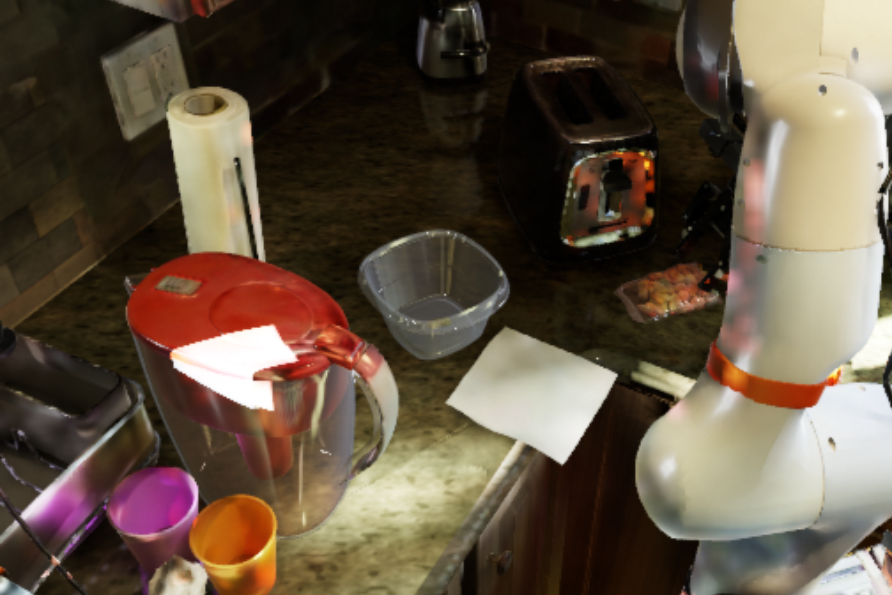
How wide is the white paper sheet @ (560, 397), so I know how far to open the claw? In meters, please. 0.16
The clear plastic bowl @ (443, 257): how wide? In meters, please. 0.15
